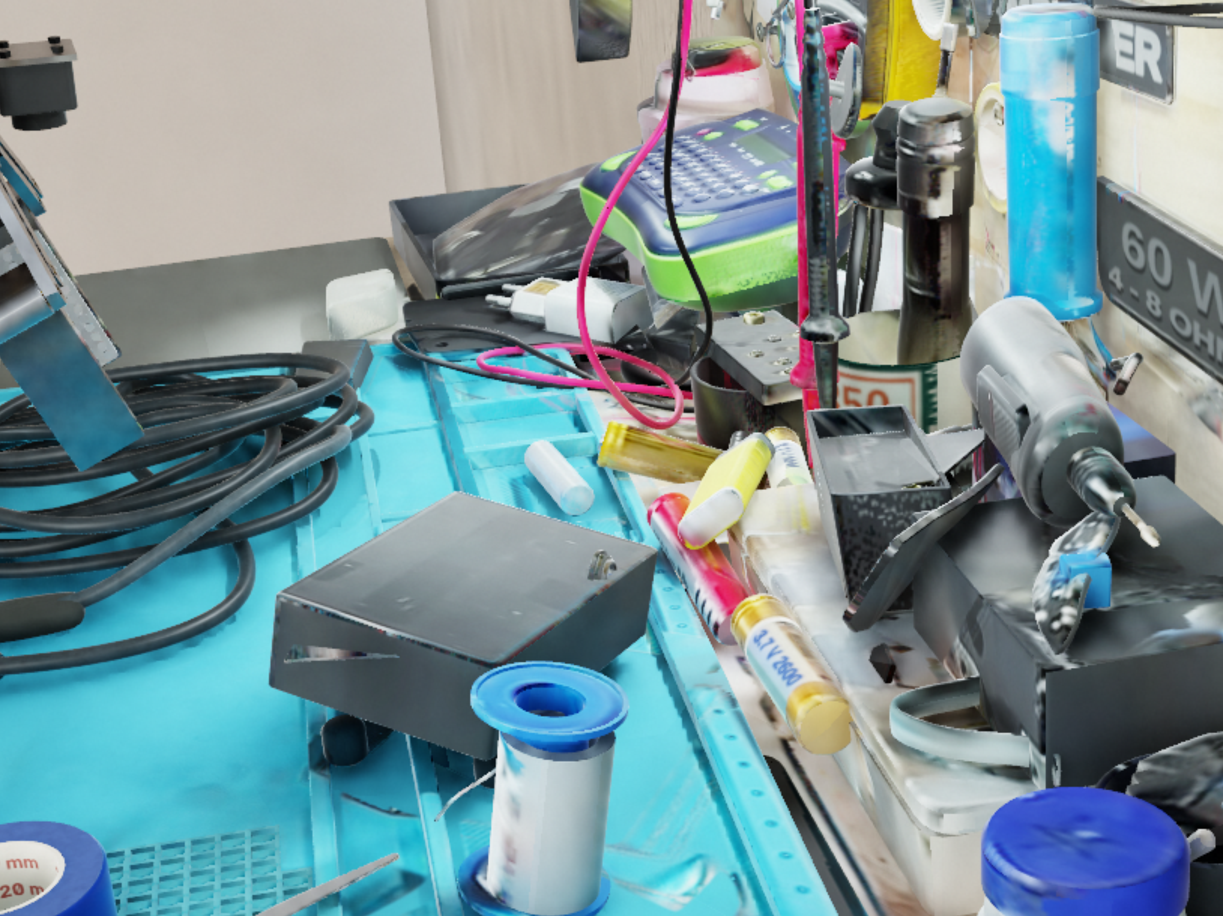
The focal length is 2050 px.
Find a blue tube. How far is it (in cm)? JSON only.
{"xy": [1043, 122], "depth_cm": 63.5}
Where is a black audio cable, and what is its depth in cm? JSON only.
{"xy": [199, 401], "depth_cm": 86.1}
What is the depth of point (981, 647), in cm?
53.9
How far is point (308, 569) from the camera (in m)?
0.731
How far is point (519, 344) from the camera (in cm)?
90.8
